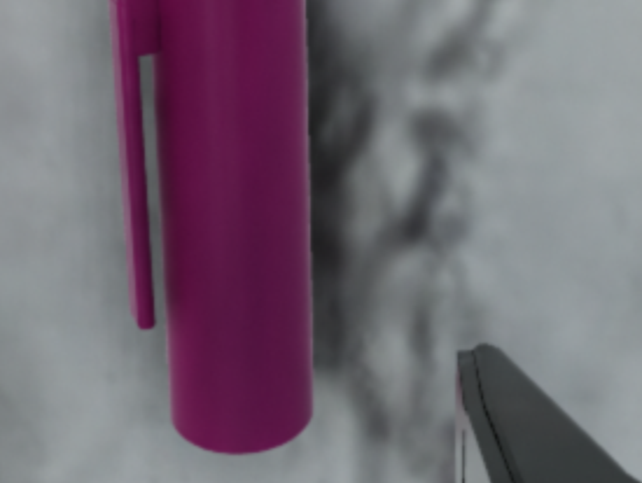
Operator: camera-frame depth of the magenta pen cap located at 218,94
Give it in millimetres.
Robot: The camera is 132 mm from the magenta pen cap located at 218,94.
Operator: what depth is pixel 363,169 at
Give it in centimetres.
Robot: It's roughly 14.9 cm from the lens.
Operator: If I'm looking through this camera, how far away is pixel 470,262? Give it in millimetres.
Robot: Maybe 153 mm.
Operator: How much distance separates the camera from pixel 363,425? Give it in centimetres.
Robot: The camera is 16.3 cm from pixel 363,425.
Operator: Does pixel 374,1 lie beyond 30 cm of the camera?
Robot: No
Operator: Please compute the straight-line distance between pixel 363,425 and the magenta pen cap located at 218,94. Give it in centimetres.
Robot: Best guess: 4.4 cm.
